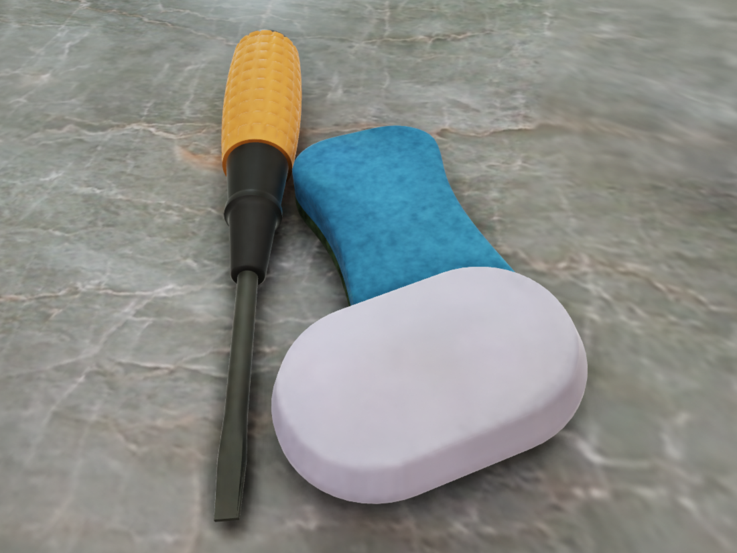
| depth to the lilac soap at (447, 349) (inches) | 5.7 |
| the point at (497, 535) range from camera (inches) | 5.8 |
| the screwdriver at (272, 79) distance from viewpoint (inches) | 8.7 |
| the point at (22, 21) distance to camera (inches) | 11.6 |
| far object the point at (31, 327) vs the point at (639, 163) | point at (639, 163) |
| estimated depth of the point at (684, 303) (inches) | 7.4 |
